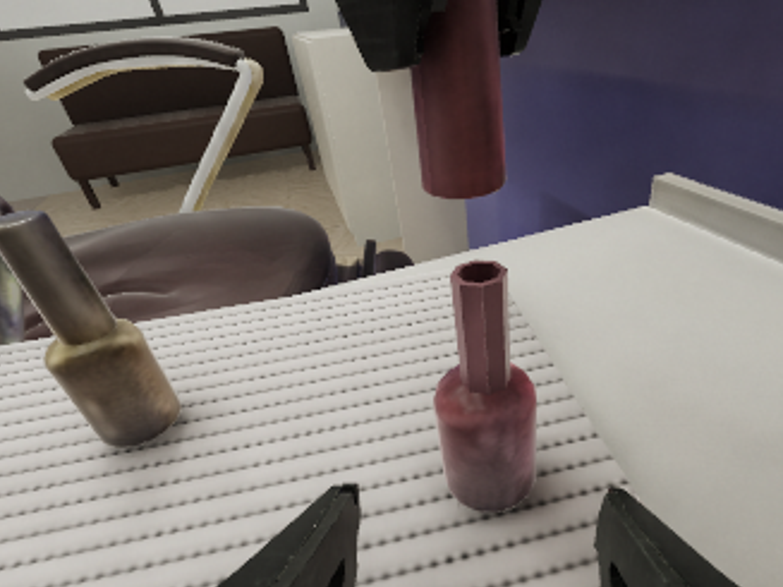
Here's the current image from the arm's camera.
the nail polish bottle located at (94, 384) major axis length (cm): 3.9
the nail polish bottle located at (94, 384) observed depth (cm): 14.6
